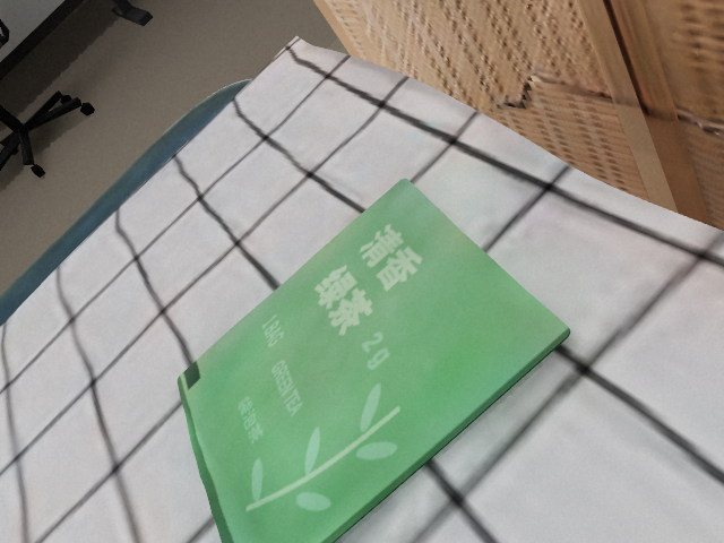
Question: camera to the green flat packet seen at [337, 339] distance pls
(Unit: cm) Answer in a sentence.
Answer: The green flat packet seen at [337, 339] appears at a camera distance of 18.6 cm.

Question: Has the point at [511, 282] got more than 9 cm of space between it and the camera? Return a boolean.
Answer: true

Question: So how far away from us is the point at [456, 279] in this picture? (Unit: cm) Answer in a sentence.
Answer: In this image, the depth of the point at [456, 279] is roughly 17.7 cm.

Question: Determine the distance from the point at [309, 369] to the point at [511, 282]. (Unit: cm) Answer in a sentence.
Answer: The vector from the point at [309, 369] to the point at [511, 282] has a length of 6.0 cm.

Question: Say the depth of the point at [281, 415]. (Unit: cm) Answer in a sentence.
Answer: Looking through the camera, the point at [281, 415] is about 18.1 cm away.

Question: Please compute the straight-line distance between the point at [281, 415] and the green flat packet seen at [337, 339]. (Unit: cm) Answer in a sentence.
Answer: The Euclidean distance from the point at [281, 415] to the green flat packet seen at [337, 339] measures 2.6 cm.

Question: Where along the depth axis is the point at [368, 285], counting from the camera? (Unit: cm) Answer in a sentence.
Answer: The range from the camera to the point at [368, 285] is 19.4 cm.

